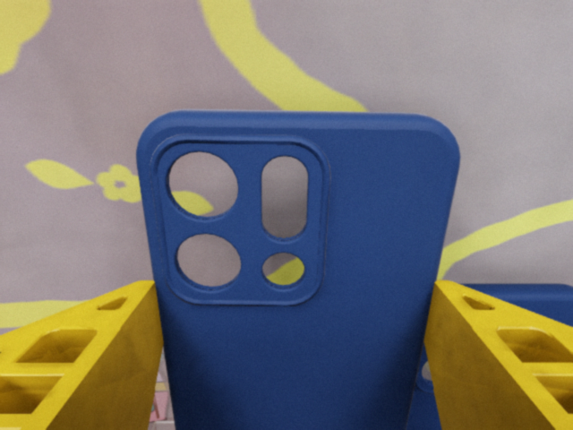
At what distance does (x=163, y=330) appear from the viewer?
0.319 feet

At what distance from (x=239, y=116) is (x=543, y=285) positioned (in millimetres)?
140

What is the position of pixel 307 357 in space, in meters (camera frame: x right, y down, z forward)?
(0.006, 0.040, 0.101)

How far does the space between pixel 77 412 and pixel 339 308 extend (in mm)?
60

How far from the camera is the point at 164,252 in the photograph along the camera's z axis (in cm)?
8.6

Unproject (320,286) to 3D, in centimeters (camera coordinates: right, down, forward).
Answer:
(0.9, 1.8, 9.0)

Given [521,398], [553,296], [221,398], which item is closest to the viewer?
[521,398]

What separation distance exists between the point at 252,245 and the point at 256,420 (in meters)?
0.060

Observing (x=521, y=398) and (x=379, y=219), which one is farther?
(x=379, y=219)

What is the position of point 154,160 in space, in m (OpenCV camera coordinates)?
(-0.028, -0.012, 0.078)

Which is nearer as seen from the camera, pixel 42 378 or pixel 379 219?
pixel 42 378

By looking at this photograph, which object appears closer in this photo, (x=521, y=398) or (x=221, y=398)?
(x=521, y=398)

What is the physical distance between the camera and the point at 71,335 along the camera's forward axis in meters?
0.077

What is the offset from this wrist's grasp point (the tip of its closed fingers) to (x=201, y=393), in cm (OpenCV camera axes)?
(-2.7, 3.1, 0.6)

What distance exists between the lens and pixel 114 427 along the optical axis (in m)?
0.073

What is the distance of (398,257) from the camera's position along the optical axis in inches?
3.49

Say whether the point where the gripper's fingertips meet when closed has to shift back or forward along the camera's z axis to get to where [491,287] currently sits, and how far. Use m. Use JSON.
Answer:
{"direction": "forward", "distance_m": 0.044}

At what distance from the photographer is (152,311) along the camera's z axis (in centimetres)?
9.1

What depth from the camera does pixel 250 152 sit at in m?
0.077

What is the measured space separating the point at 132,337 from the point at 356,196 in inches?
2.33

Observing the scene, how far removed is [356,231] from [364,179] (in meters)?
0.013

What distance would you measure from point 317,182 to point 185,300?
0.045 meters

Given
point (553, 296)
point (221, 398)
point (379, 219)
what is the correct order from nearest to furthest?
point (379, 219) < point (221, 398) < point (553, 296)

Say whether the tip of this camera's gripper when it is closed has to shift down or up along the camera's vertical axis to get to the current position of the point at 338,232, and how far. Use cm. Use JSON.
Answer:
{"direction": "up", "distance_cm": 1.7}

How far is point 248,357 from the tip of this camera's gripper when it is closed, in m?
0.022

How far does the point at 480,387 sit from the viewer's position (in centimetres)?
7.2

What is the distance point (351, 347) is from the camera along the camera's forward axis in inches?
3.91
